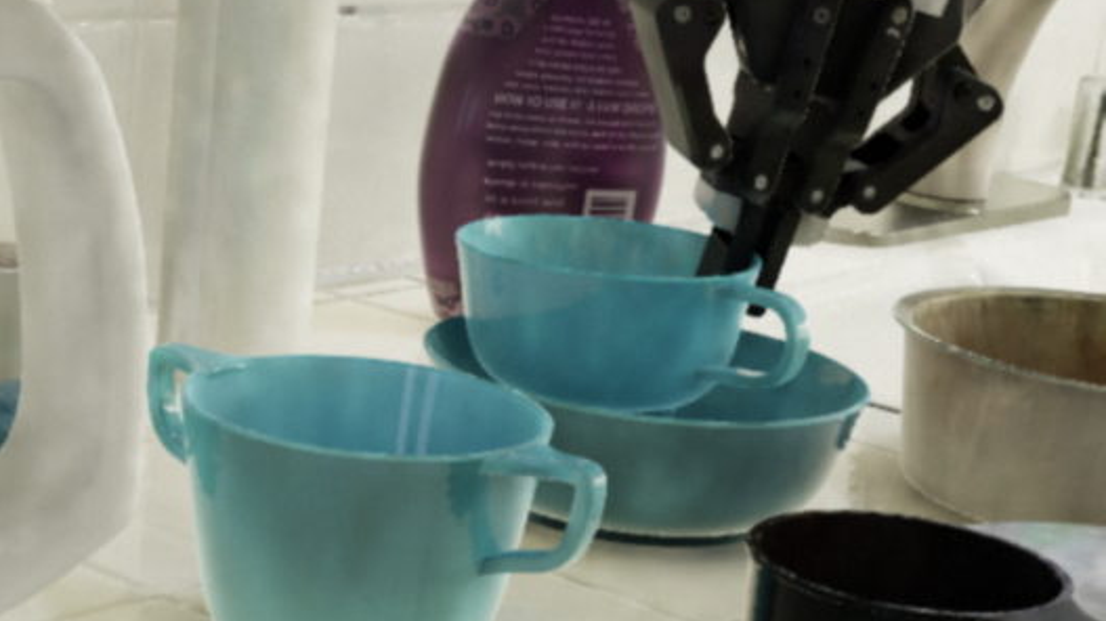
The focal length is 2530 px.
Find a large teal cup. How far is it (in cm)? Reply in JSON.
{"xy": [389, 575], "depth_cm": 63.0}
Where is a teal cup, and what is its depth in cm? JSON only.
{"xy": [634, 280], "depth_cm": 78.1}
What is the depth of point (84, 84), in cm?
45.1
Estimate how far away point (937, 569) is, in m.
0.631
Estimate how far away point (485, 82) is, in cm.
100.0
